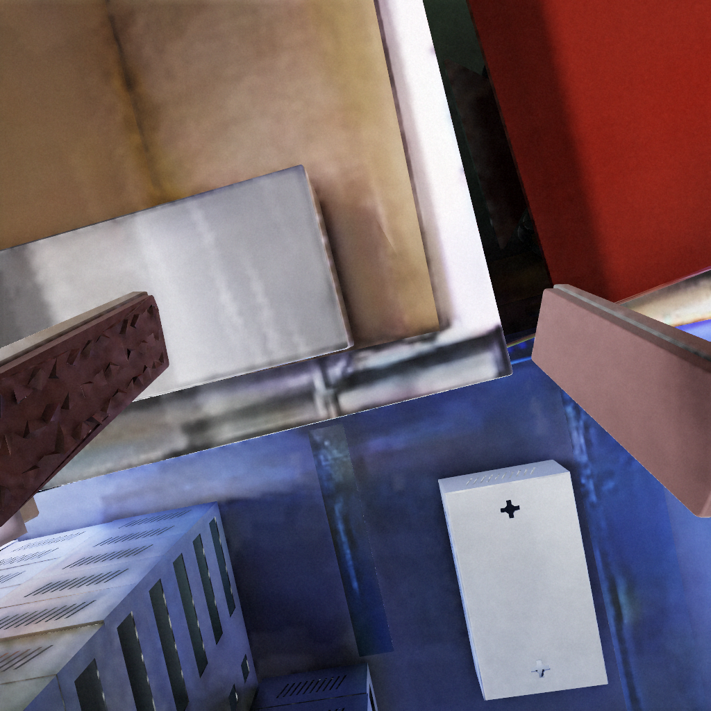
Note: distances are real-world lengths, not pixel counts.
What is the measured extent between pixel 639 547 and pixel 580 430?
0.10 meters

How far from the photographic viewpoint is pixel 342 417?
0.31 m

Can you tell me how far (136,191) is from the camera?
7.57 inches

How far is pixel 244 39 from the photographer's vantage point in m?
0.18

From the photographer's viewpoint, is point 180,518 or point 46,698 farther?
point 180,518

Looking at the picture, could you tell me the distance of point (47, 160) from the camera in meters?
0.19

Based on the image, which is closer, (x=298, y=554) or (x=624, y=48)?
(x=298, y=554)

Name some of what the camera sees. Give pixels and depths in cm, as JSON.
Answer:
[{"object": "white box", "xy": [509, 585], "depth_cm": 28.3}]

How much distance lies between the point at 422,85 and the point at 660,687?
18.57 inches

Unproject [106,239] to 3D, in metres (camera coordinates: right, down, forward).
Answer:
(-0.102, -0.047, 0.156)

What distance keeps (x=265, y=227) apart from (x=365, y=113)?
8.3cm

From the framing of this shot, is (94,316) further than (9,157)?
No

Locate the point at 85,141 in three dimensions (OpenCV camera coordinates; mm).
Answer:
(-136, -108, 192)

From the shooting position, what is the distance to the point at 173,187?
19.1cm

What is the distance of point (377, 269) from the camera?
187 millimetres

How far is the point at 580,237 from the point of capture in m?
0.47

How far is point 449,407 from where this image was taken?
306 millimetres

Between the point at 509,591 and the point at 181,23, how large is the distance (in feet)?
1.33
